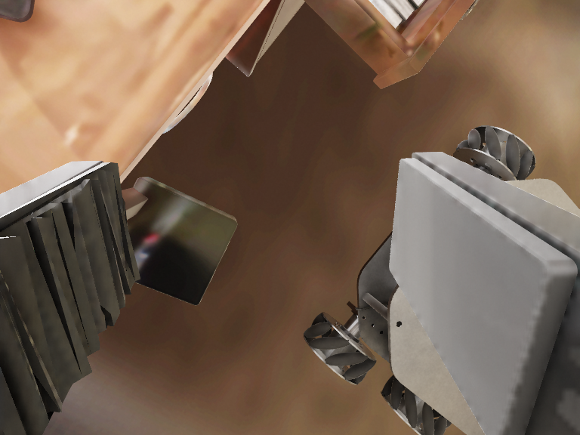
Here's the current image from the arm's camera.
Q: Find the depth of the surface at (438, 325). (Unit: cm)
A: 6.1cm
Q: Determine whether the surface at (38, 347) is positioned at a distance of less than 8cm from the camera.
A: Yes
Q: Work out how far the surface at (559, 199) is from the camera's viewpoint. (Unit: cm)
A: 76.6cm
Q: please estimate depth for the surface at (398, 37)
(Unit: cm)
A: 43.3cm
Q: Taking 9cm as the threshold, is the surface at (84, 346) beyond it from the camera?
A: No
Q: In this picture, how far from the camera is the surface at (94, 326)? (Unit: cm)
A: 6.4cm
